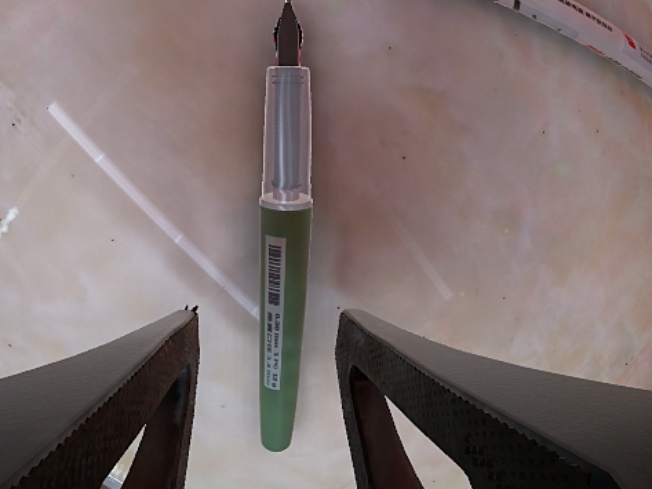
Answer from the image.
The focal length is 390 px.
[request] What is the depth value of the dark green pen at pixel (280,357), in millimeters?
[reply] 95
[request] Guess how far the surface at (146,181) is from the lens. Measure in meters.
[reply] 0.08
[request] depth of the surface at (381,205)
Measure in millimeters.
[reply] 96
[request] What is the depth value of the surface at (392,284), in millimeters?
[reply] 106
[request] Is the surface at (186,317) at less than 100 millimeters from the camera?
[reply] yes
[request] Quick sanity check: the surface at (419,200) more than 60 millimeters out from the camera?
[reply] yes
